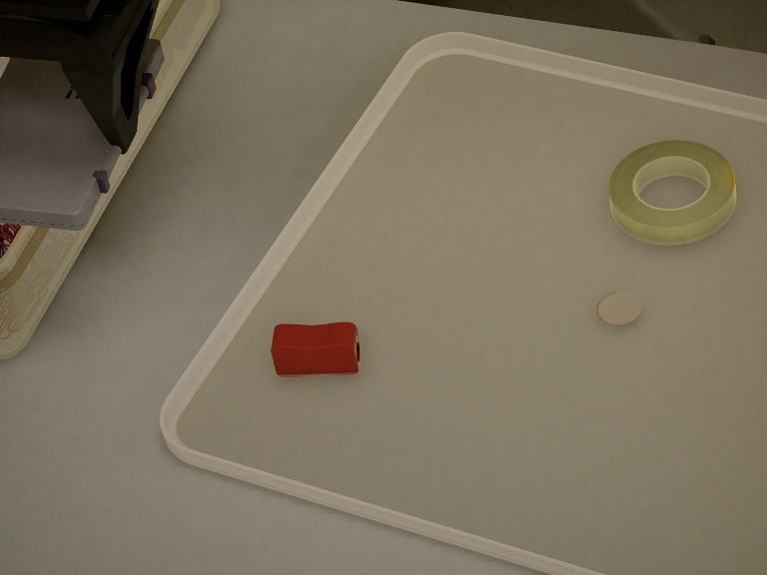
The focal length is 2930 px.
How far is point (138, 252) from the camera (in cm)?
123.3
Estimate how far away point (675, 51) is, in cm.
127.3
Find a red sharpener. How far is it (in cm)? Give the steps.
Pixel: (296, 352)
Edges: (270, 349), (360, 346)
Span in the image = sqrt((360 - 270)**2 + (349 - 346)**2) = 90 px
Physical span ~ 3.6 cm
Distance from the camera = focal length * physical span / span in the image = 2930 * 3.6 / 90 = 117.2 cm
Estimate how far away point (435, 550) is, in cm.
109.9
